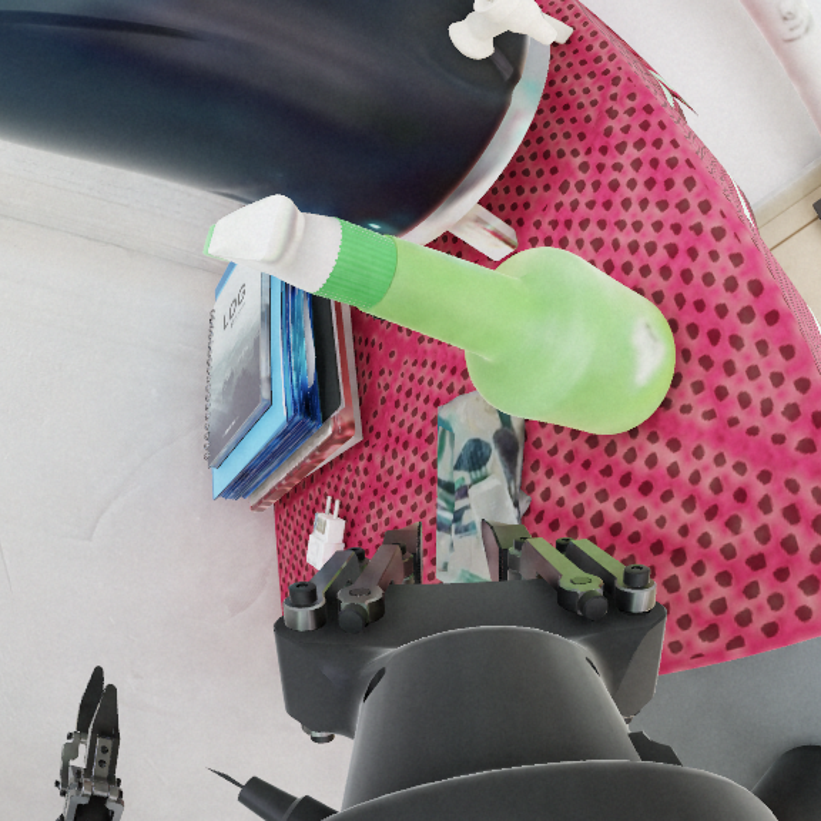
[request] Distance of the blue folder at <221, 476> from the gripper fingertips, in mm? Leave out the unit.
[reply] 424
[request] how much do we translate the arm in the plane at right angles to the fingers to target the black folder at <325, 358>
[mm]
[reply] left 104 / up 78
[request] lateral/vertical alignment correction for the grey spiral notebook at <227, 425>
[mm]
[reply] left 220 / up 10
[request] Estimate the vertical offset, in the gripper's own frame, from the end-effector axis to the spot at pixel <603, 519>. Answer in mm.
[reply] down 14
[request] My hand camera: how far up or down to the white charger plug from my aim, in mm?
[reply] down 79
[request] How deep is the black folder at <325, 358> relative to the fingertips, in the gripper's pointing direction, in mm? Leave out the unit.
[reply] 272
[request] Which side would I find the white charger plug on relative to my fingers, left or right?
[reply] left
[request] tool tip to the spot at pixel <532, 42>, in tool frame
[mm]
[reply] right 57 / up 281 / forward 77
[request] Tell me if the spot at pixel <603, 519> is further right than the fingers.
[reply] Yes.
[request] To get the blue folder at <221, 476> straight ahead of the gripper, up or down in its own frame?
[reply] down
